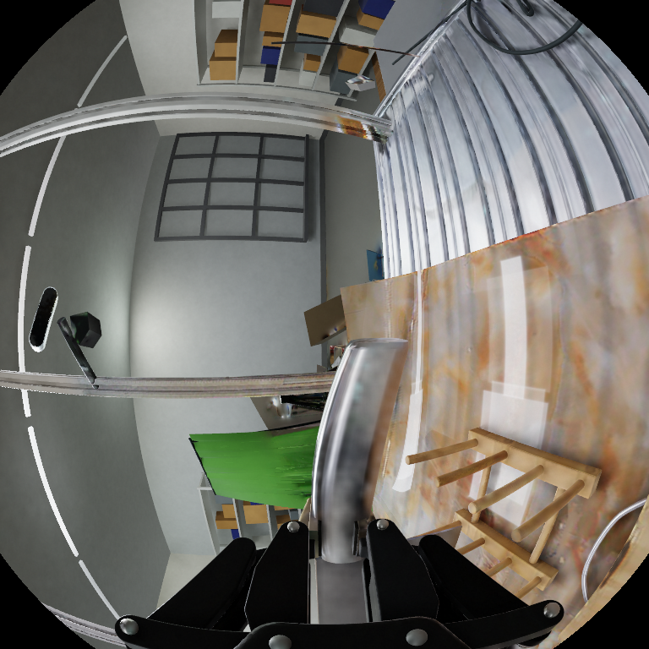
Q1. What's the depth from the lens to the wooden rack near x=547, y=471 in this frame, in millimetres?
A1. Roughly 153 mm.

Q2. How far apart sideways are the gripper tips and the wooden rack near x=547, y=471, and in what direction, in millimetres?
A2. Right by 182 mm.

